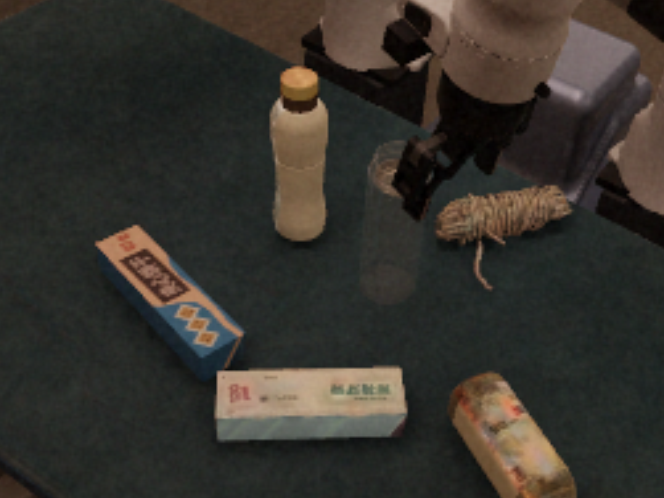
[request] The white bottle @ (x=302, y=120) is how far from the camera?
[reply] 105.6 centimetres
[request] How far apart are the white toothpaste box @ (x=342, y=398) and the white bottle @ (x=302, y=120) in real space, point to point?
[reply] 30.4 centimetres
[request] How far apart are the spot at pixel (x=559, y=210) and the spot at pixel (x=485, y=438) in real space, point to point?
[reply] 38.3 centimetres
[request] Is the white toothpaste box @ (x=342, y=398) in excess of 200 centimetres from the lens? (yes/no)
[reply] No
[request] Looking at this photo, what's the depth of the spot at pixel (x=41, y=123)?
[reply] 132.4 centimetres
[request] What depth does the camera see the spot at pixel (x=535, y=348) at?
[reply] 107.7 centimetres
